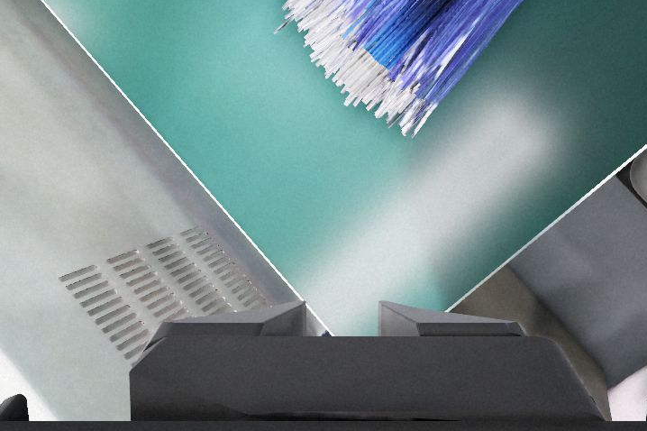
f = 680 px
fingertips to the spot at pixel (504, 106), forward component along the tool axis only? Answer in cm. About 12.7 cm along the axis.
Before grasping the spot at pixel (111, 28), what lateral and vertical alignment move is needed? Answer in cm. Shift it 12.5 cm left and 7.7 cm up.
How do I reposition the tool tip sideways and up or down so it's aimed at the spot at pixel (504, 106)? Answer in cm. It needs 7.3 cm right and 4.4 cm up.
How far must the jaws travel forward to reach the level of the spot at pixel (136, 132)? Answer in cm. It's 34.1 cm.
